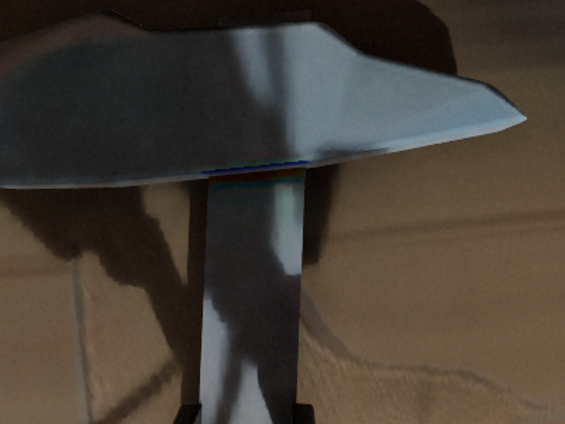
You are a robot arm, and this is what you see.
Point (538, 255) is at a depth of 18.3 centimetres.
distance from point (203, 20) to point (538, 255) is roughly 15.3 centimetres
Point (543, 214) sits 18.2 centimetres from the camera.
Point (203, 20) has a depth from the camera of 18.1 centimetres.
